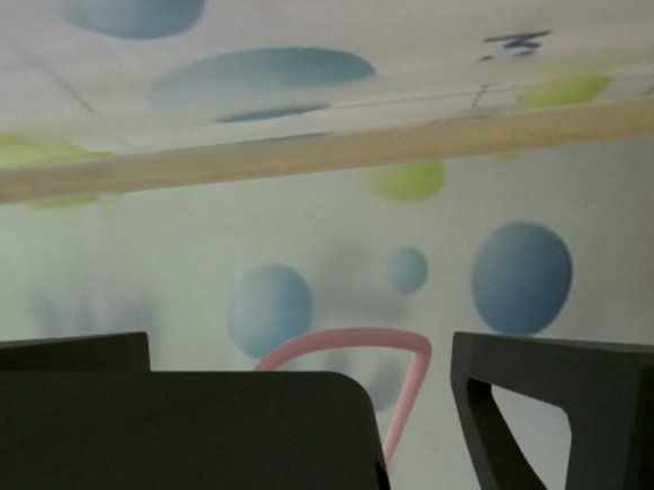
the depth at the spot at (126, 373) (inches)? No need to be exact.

3 inches

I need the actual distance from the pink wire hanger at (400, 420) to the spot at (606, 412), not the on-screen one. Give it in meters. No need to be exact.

0.07 meters

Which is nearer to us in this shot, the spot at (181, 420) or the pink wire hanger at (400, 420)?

the spot at (181, 420)

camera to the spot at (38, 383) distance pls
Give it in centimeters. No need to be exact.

7 centimeters

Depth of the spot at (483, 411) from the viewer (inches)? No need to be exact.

5 inches

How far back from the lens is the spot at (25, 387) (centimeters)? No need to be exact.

6 centimeters

